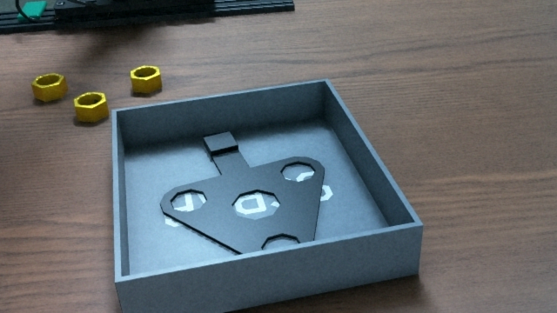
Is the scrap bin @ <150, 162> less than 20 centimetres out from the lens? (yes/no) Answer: no
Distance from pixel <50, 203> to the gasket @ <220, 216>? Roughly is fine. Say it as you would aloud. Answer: fourteen centimetres
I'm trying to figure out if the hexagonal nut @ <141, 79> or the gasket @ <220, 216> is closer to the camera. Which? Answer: the gasket
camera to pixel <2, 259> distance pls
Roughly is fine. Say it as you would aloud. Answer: forty-five centimetres
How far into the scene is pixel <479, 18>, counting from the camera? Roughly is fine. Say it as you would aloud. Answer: seventy-eight centimetres
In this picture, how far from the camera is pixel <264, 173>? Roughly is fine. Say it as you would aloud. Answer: fifty-one centimetres
